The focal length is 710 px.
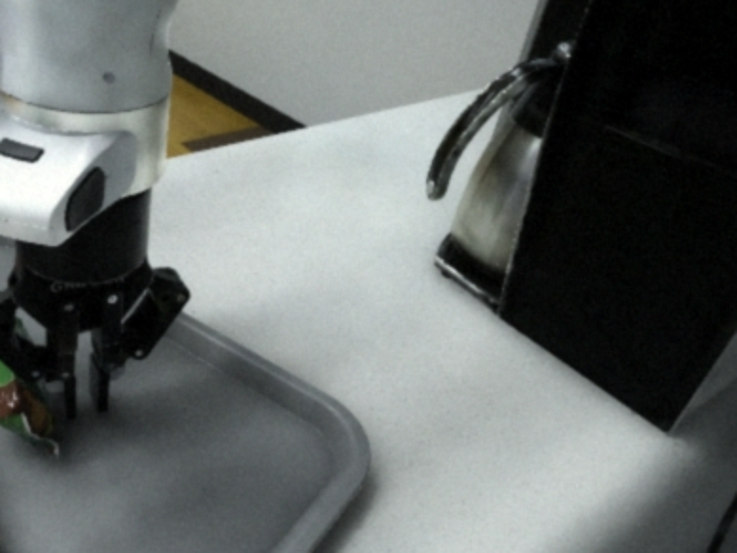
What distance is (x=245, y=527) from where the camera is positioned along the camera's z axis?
413mm

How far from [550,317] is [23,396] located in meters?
0.42

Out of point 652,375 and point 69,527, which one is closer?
point 69,527

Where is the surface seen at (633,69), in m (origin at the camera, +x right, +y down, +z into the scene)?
(0.176, -0.141, 0.531)

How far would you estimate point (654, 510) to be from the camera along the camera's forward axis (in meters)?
0.51

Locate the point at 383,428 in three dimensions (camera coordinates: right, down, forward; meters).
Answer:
(0.009, 0.109, 0.514)

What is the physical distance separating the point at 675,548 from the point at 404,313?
0.26 meters

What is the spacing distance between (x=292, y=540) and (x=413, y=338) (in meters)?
0.25

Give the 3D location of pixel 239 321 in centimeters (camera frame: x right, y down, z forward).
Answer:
(-10.7, 3.7, 57.6)

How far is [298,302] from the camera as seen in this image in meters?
0.62

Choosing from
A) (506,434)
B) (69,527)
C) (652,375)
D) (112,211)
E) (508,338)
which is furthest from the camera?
(508,338)

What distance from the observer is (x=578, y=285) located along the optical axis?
0.60m

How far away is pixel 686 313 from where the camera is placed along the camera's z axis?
1.790ft

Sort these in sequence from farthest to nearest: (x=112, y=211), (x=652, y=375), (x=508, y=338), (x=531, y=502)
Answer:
1. (x=508, y=338)
2. (x=652, y=375)
3. (x=531, y=502)
4. (x=112, y=211)

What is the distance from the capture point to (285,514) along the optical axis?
0.43m

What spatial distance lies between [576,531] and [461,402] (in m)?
0.12

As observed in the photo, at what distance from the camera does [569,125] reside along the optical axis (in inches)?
22.45

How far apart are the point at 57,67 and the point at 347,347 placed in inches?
13.66

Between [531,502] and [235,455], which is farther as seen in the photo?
[531,502]

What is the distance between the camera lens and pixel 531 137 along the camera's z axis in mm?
649

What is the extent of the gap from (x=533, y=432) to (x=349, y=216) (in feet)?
1.02

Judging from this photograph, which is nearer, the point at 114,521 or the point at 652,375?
the point at 114,521

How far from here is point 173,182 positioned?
74.5cm
